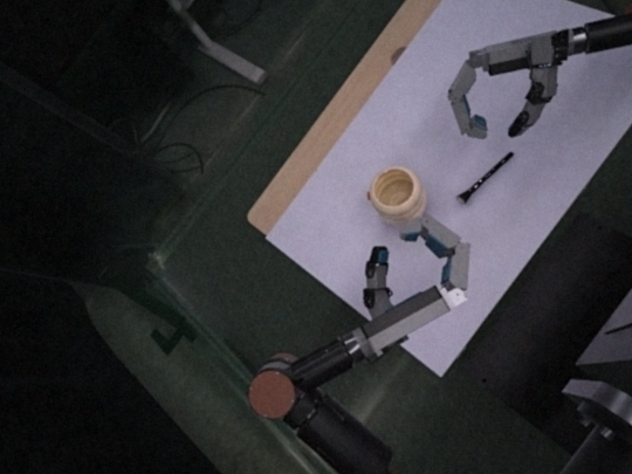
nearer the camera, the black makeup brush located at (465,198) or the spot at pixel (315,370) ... spot at pixel (315,370)
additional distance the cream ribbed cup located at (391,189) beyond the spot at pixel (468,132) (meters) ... 0.21
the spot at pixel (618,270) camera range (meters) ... 1.11
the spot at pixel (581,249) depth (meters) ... 1.15
